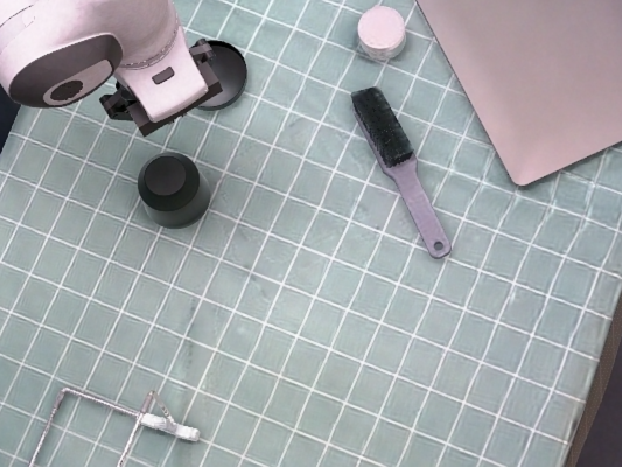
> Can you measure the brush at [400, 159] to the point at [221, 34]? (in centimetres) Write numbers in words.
twenty-seven centimetres
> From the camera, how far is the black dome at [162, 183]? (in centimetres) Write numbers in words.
one hundred ninety-one centimetres
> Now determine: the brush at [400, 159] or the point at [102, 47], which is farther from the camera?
the brush at [400, 159]
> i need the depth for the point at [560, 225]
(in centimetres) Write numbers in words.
one hundred ninety-one centimetres
